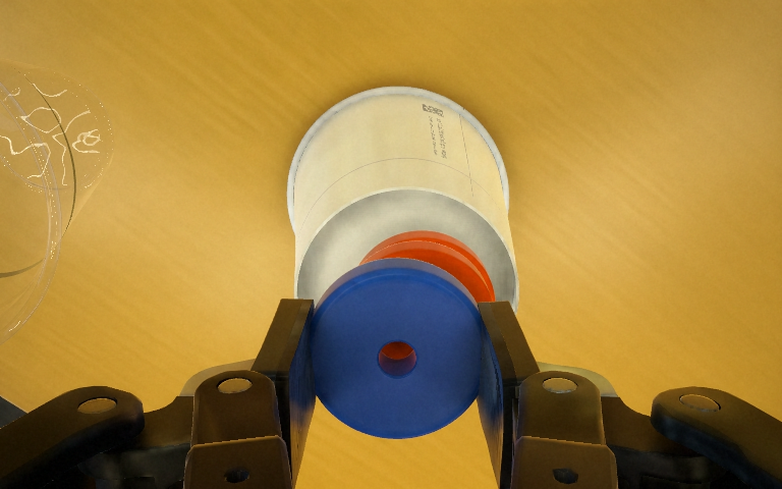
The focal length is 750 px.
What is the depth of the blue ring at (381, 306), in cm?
15.7
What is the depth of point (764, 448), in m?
0.10
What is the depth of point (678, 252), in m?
0.31
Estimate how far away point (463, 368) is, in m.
0.15
